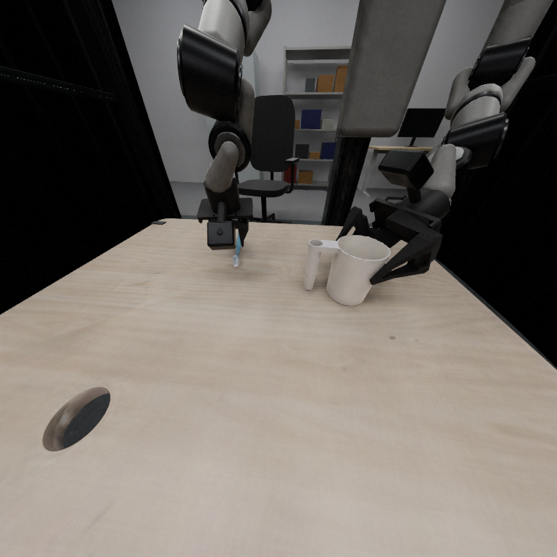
the white cup near (349, 256) depth value ... 22.2 centimetres.
pixel (383, 112) depth value ... 44.3 centimetres.
pixel (157, 322) depth value ... 25.2 centimetres.
pixel (271, 109) depth value ... 147.3 centimetres.
pixel (366, 476) depth value ... 13.9 centimetres.
pixel (468, 381) depth value ... 19.5 centimetres.
pixel (225, 302) distance from lens ... 28.4 centimetres.
3D dist the white cup near (349, 256) to pixel (381, 312) ... 12.4 centimetres.
